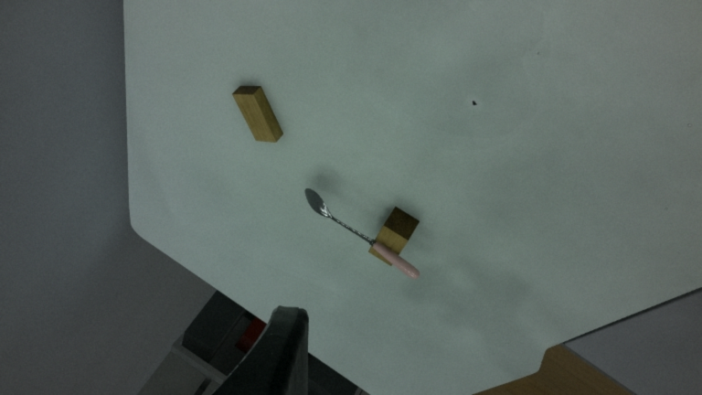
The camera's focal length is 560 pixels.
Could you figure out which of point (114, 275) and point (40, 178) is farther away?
Point (114, 275).

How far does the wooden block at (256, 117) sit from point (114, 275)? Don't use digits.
Six hundred ninety-three millimetres.

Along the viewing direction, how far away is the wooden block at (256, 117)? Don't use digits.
Five hundred forty-three millimetres.

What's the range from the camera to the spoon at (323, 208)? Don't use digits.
Five hundred sixty-five millimetres.

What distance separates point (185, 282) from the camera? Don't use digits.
One thousand seven hundred ninety-one millimetres.

